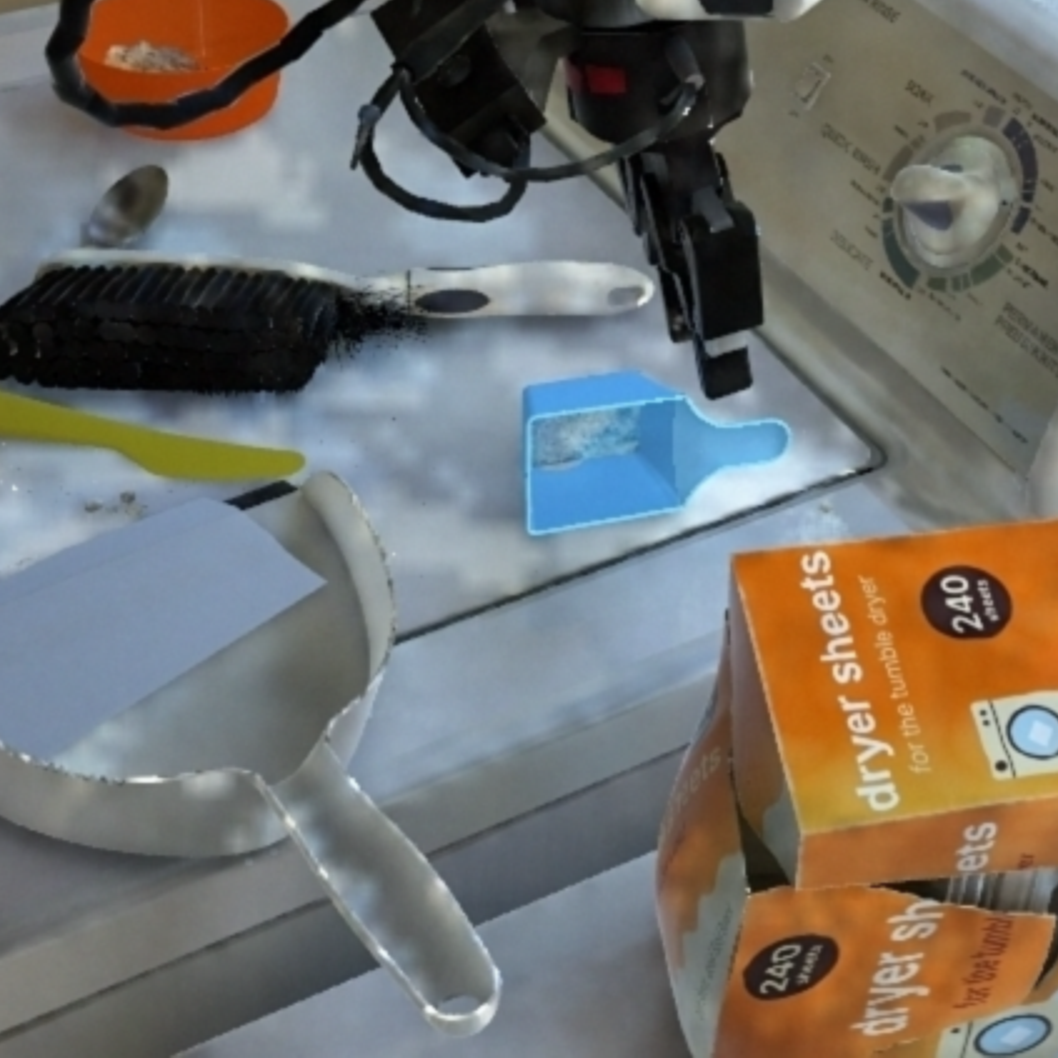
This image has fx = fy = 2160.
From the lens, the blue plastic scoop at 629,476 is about 100 cm away.
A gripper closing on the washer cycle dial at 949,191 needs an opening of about 6 cm.
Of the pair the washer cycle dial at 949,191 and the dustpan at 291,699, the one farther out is the washer cycle dial.
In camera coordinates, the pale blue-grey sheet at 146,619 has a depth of 89 cm.
